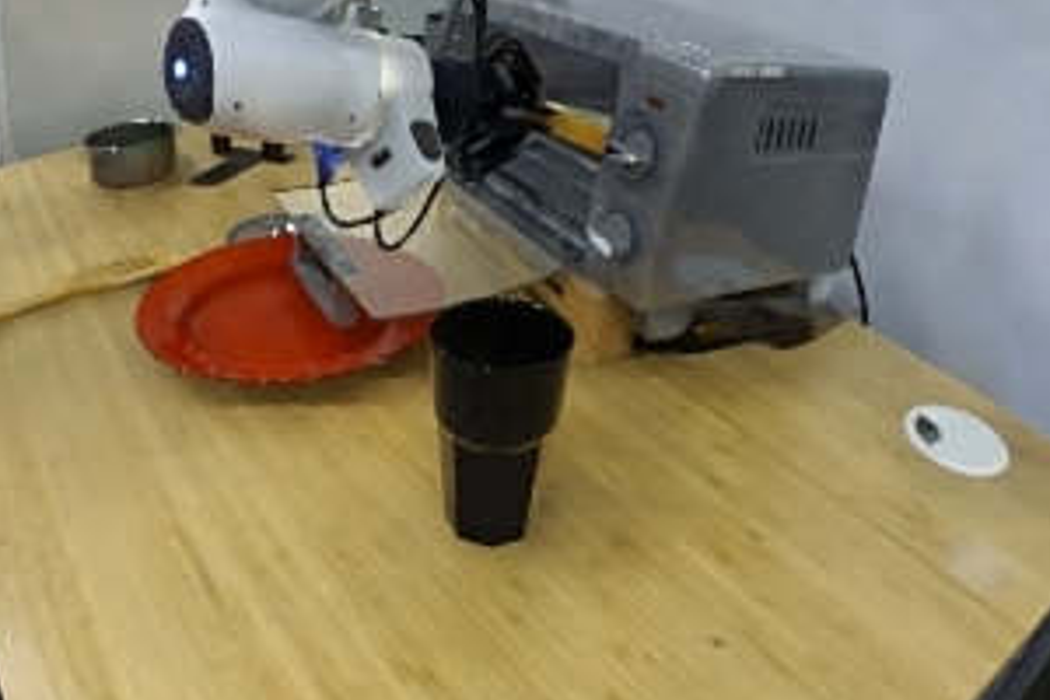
Prompt: The black cup at pixel x=495, y=477, length end to end (inches)? No need to be exact. Number only.
Response: 6

Prompt: In this image, which is closer: the metal pot at pixel x=120, y=159 or the wooden spatula at pixel x=96, y=278?
Response: wooden spatula

Prompt: Does the black cup at pixel x=495, y=477 surpass 1.4 inches in width?
Response: Yes.

